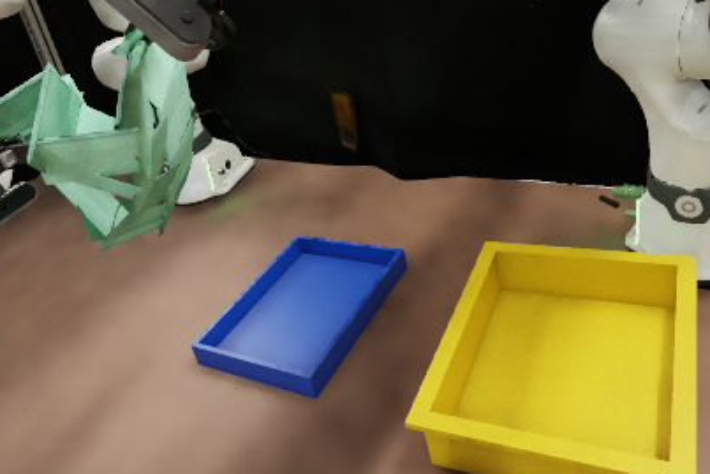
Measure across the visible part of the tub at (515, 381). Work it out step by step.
Physical size ≈ 28.6 cm
Edge pixels: (446, 331), (695, 393)
Apparent size = √((695 − 446)² + (393 − 331)²) = 257 px
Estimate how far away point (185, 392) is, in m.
0.959
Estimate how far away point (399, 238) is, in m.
1.201
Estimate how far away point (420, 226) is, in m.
1.223
